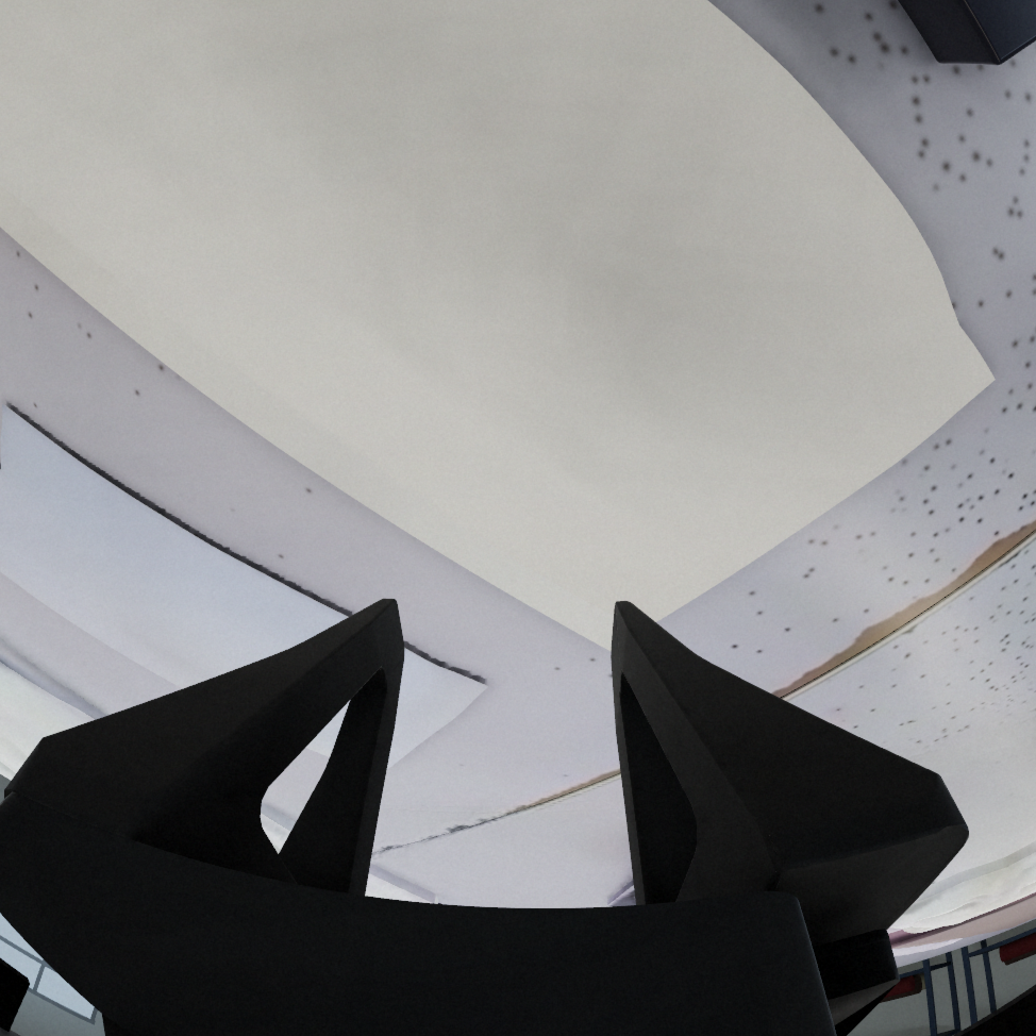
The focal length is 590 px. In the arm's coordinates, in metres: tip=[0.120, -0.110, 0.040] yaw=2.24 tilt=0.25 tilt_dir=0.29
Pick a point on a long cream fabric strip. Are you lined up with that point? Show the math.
Long cream fabric strip: at (378, 78)
Spot straight below the gripper: (539, 446)
Offset right in the image ≈ -0.036 m
Offset up in the image ≈ 0.099 m
Image right, in the arm's axes = (cos(yaw), sin(yaw)) = (cos(2.24), sin(2.24)) = (-0.620, 0.784)
Image up, in the arm's axes = (-sin(yaw), cos(yaw)) = (-0.784, -0.620)
Move = offset right × image right + offset up × image up = -0.036 × (-0.620, 0.784) + 0.099 × (-0.784, -0.620) = (-0.055, -0.090) m
Target = tip + move = (0.120, -0.110) + (-0.055, -0.090) = (0.065, -0.200) m
Length of the move = √((-0.055)² + (-0.090)²) = 0.105 m
Lined up (within 0.02 m)? 0.105 ≥ 0.02, so no
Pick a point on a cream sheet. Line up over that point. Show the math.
Cream sheet: at (386, 490)
Spot straight below the gripper: (539, 446)
Offset right in the image ≈ -0.048 m
Offset up in the image ≈ -0.020 m
Image right, in the arm's axes = (cos(yaw), sin(yaw)) = (cos(2.24), sin(2.24)) = (-0.620, 0.784)
Image up, in the arm's axes = (-sin(yaw), cos(yaw)) = (-0.784, -0.620)
Move = offset right × image right + offset up × image up = -0.048 × (-0.620, 0.784) + (-0.020) × (-0.784, -0.620) = (0.045, -0.025) m
Target = tip + move = (0.120, -0.110) + (0.045, -0.025) = (0.165, -0.135) m
Length of the move = √(0.045² + (-0.025)²) = 0.051 m
Lined up before moving (within 0.02 m)? 0.051 ≥ 0.02, so no
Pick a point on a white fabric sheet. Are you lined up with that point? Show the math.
White fabric sheet: at (182, 588)
Spot straight below the gripper: (539, 446)
Offset right in the image ≈ -0.163 m
Offset up in the image ≈ -0.087 m
Image right, in the arm's axes = (cos(yaw), sin(yaw)) = (cos(2.24), sin(2.24)) = (-0.620, 0.784)
Image up, in the arm's axes = (-sin(yaw), cos(yaw)) = (-0.784, -0.620)
Move = offset right × image right + offset up × image up = -0.163 × (-0.620, 0.784) + (-0.087) × (-0.784, -0.620) = (0.169, -0.074) m
Target = tip + move = (0.120, -0.110) + (0.169, -0.074) = (0.289, -0.184) m
Length of the move = √(0.169² + (-0.074)²) = 0.184 m
Lined up (within 0.02 m)? 0.184 ≥ 0.02, so no
